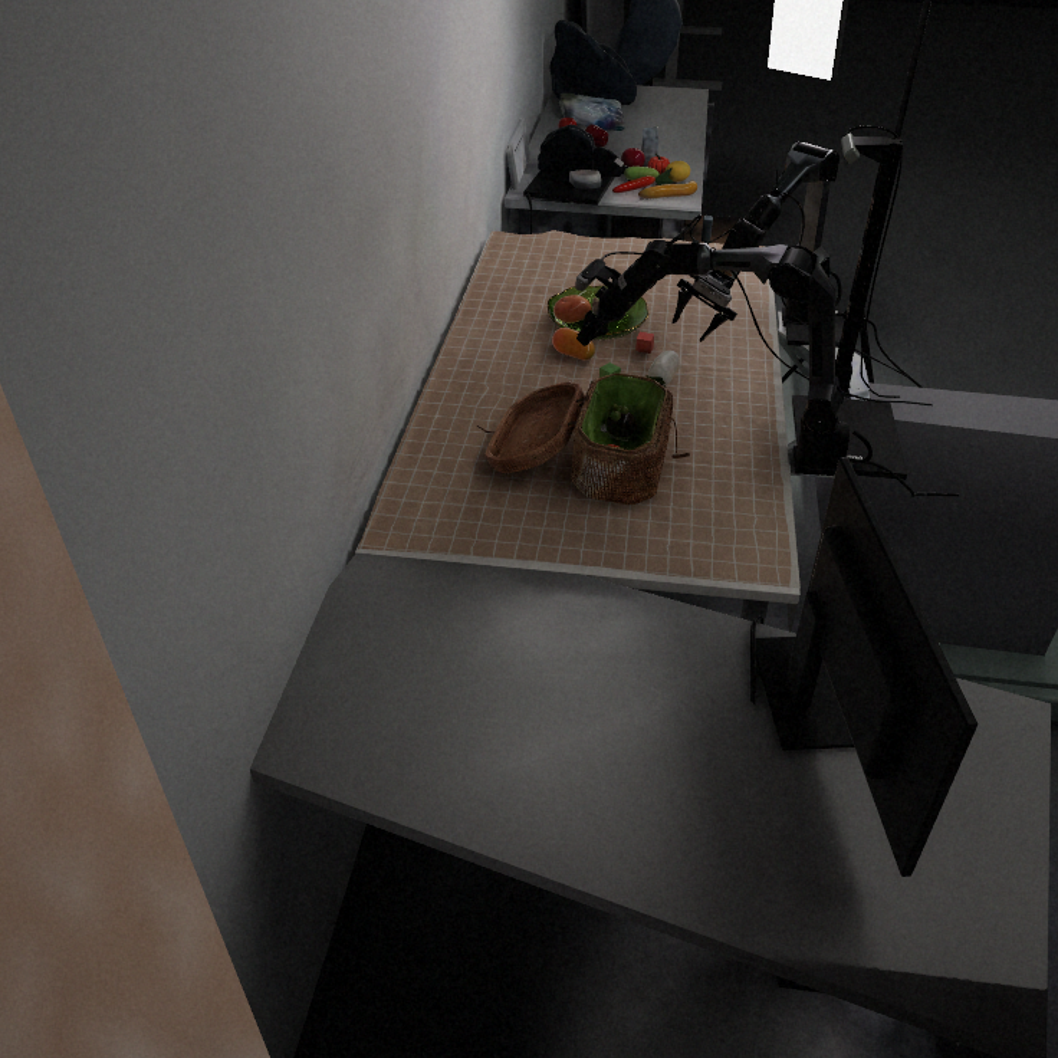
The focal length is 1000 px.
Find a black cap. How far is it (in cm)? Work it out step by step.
Pixel: (564, 144)
Edge pixels: (540, 145), (614, 153)
Size in the image = sqrt((614 - 540)^2 + (153 - 145)^2) = 74 px
True size: about 23.8 cm
Depth = focal length * true size / size in the image = 1000 * 23.8 / 74 = 321.6 cm
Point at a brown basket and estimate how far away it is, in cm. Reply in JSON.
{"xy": [541, 414], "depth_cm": 205.3}
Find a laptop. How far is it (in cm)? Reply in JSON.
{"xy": [549, 187], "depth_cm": 308.9}
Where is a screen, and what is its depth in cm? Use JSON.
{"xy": [867, 689], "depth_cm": 125.0}
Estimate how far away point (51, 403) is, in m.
0.883
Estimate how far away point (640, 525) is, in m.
1.852
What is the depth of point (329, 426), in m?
1.649
